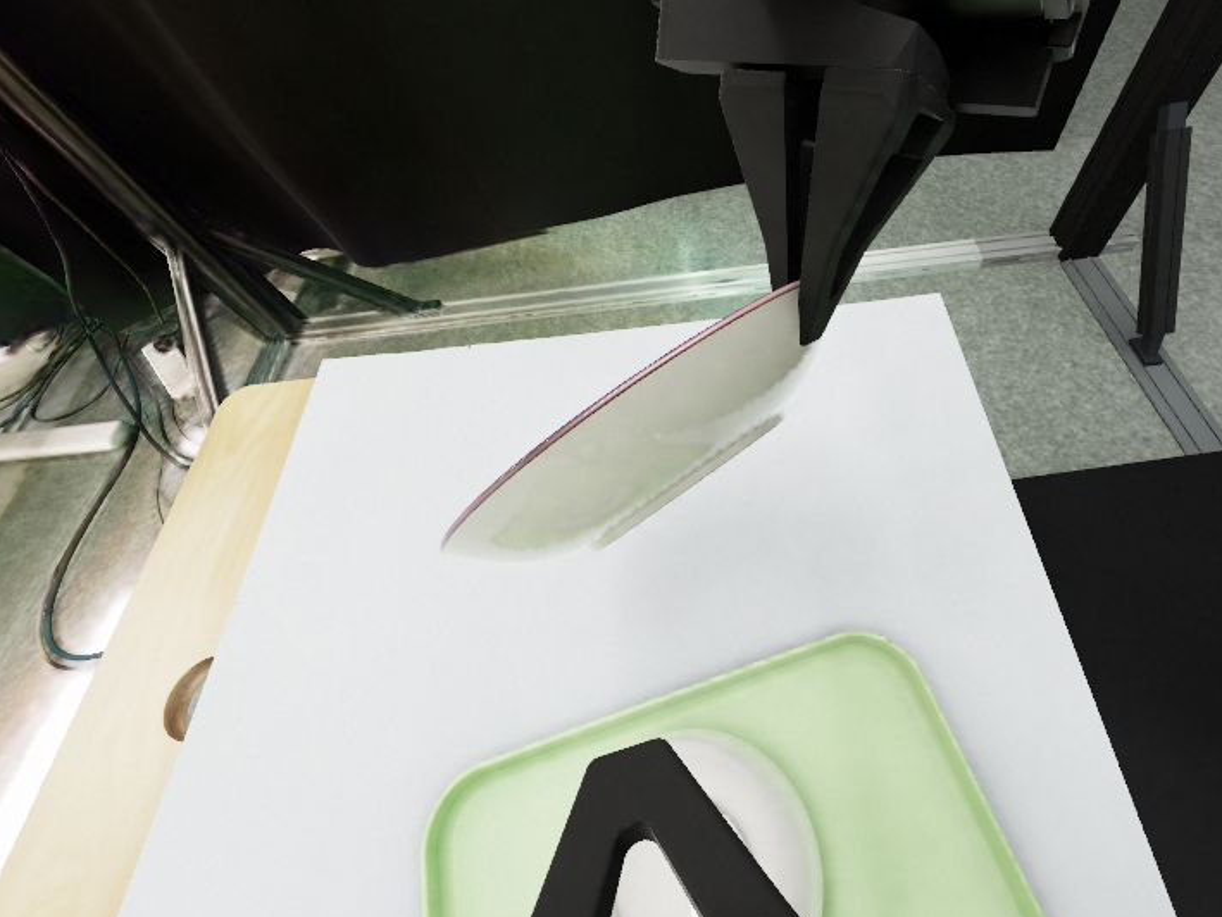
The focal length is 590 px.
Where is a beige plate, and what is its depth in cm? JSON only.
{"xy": [659, 454], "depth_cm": 16.9}
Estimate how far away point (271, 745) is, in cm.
33.2
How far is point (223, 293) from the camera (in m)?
1.279
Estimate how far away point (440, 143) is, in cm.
132.8
